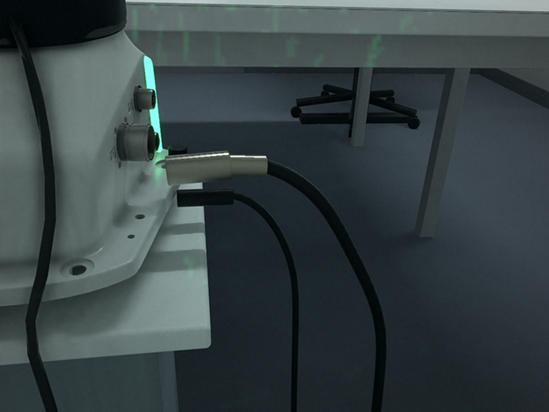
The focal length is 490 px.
### Is the spot at (378, 151) set back farther from the camera than the spot at (306, 307)?
yep

### Is the spot at (162, 228) set back farther from the camera than the spot at (515, 168)?
nope

### Is the spot at (209, 132) set back farther from the camera than the spot at (450, 257)?
yep

